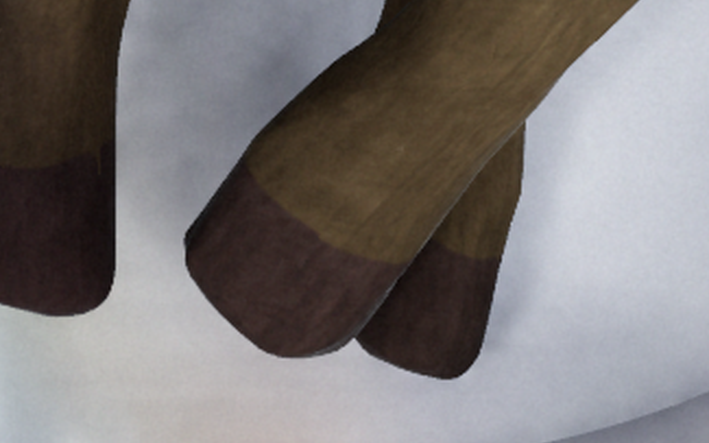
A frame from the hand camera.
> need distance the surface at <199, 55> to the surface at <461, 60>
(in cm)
about 6 centimeters
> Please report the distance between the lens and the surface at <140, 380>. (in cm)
about 29 centimeters
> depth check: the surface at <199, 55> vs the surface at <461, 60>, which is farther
the surface at <199, 55>
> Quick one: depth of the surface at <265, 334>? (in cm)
about 25 centimeters
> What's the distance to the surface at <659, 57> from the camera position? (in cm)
about 27 centimeters
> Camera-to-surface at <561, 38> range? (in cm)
about 23 centimeters
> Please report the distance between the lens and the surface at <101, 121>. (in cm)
about 23 centimeters
